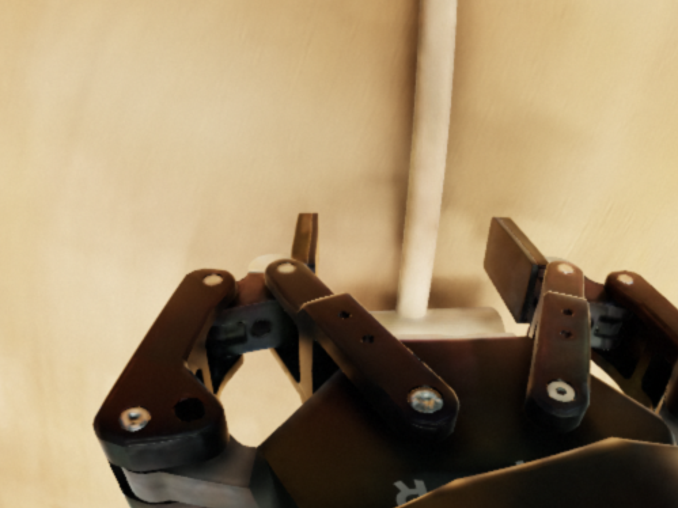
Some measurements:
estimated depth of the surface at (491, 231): 16.4 cm
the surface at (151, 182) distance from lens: 17.0 cm
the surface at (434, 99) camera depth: 14.4 cm
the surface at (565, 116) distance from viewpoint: 16.2 cm
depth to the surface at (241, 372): 21.5 cm
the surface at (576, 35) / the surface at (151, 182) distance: 17.1 cm
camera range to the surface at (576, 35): 14.7 cm
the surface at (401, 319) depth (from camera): 17.7 cm
